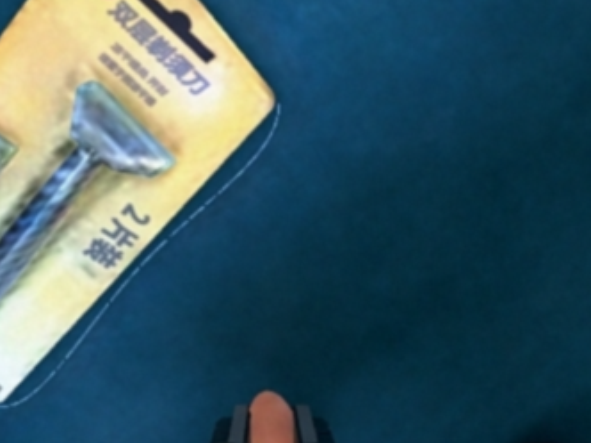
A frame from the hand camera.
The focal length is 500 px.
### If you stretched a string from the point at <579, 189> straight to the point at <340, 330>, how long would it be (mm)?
119mm

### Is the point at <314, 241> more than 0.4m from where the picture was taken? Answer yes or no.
No

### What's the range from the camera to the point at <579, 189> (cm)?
22.3cm

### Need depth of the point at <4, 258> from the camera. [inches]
7.6in

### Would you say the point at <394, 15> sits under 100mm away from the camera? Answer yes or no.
No

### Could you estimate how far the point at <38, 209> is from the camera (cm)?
19.1cm

